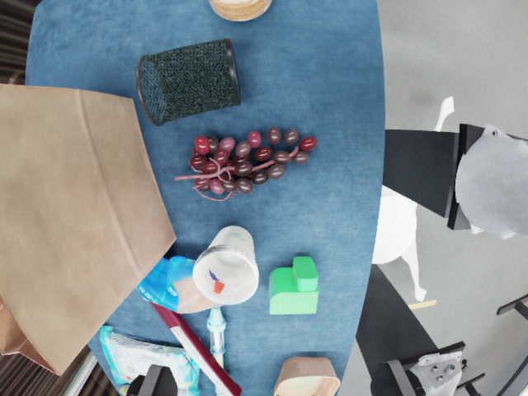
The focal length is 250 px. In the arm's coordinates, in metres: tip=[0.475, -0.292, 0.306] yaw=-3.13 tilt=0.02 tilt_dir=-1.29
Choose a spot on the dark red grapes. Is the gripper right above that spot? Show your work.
Dark red grapes: at (299, 157)
Going straight down, the gripper lands at: (268, 204)
Error right in the image ≈ 0.037 m
Error up in the image ≈ 0.064 m
Image right, in the arm's axes = (cos(yaw), sin(yaw)) = (cos(-3.13), sin(-3.13)) = (-1.000, -0.012)
Image up, in the arm's axes = (-sin(yaw), cos(yaw)) = (0.012, -1.000)
Move = error right × image right + error up × image up = 0.037 × (-1.000, -0.012) + 0.064 × (0.012, -1.000) = (-0.036, -0.064) m
Goal = tip + move = (0.475, -0.292) + (-0.036, -0.064) = (0.439, -0.356) m
Distance to move = √((-0.036)² + (-0.064)²) = 0.073 m
Lined up (within 0.02 m)? 0.073 ≥ 0.02, so no
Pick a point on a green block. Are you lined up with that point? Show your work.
Green block: at (284, 282)
Going straight down, the gripper lands at: (268, 204)
Error right in the image ≈ 0.021 m
Error up in the image ≈ -0.096 m
Image right, in the arm's axes = (cos(yaw), sin(yaw)) = (cos(-3.13), sin(-3.13)) = (-1.000, -0.012)
Image up, in the arm's axes = (-sin(yaw), cos(yaw)) = (0.012, -1.000)
Move = error right × image right + error up × image up = 0.021 × (-1.000, -0.012) + (-0.096) × (0.012, -1.000) = (-0.022, 0.096) m
Goal = tip + move = (0.475, -0.292) + (-0.022, 0.096) = (0.453, -0.196) m
Distance to move = √((-0.022)² + 0.096²) = 0.098 m
Lined up (within 0.02 m)? 0.098 ≥ 0.02, so no
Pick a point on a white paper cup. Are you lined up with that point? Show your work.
White paper cup: at (239, 271)
Going straight down, the gripper lands at: (268, 204)
Error right in the image ≈ -0.038 m
Error up in the image ≈ -0.084 m
Image right, in the arm's axes = (cos(yaw), sin(yaw)) = (cos(-3.13), sin(-3.13)) = (-1.000, -0.012)
Image up, in the arm's axes = (-sin(yaw), cos(yaw)) = (0.012, -1.000)
Move = error right × image right + error up × image up = -0.038 × (-1.000, -0.012) + (-0.084) × (0.012, -1.000) = (0.037, 0.084) m
Goal = tip + move = (0.475, -0.292) + (0.037, 0.084) = (0.512, -0.208) m
Distance to move = √(0.037² + 0.084²) = 0.092 m
Lined up (within 0.02 m)? 0.092 ≥ 0.02, so no
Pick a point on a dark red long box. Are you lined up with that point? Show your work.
Dark red long box: at (177, 328)
Going straight down, the gripper lands at: (268, 204)
Error right in the image ≈ -0.146 m
Error up in the image ≈ -0.207 m
Image right, in the arm's axes = (cos(yaw), sin(yaw)) = (cos(-3.13), sin(-3.13)) = (-1.000, -0.012)
Image up, in the arm's axes = (-sin(yaw), cos(yaw)) = (0.012, -1.000)
Move = error right × image right + error up × image up = -0.146 × (-1.000, -0.012) + (-0.207) × (0.012, -1.000) = (0.144, 0.209) m
Goal = tip + move = (0.475, -0.292) + (0.144, 0.209) = (0.619, -0.083) m
Distance to move = √(0.144² + 0.209²) = 0.254 m
Lined up (within 0.02 m)? 0.254 ≥ 0.02, so no
